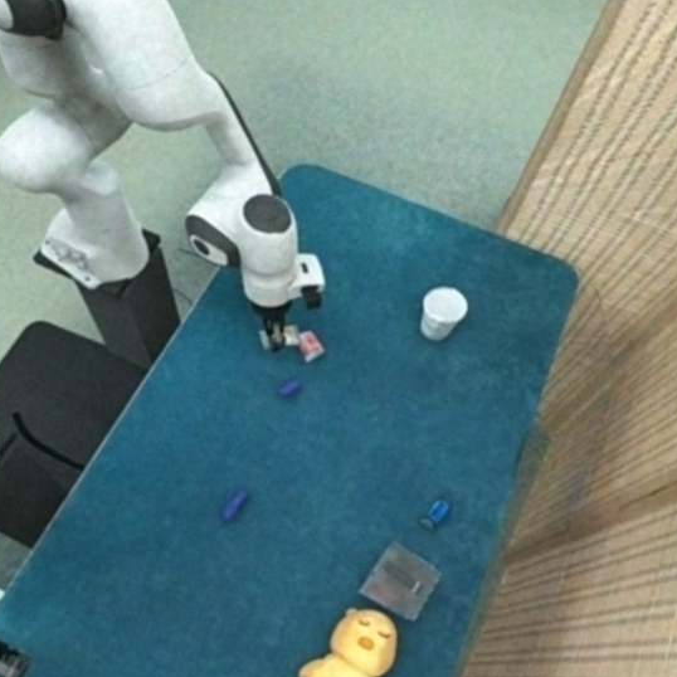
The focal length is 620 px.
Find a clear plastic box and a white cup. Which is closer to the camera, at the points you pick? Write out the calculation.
Clear plastic box: pixel (385, 581), depth ~ 93.8 cm
White cup: pixel (436, 321), depth ~ 119.1 cm
Comparison: 93.8 < 119.1
Closer to the camera: clear plastic box
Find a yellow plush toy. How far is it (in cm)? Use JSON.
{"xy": [366, 643], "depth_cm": 91.2}
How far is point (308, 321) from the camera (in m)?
1.271
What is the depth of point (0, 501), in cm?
115.1
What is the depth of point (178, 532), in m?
1.064
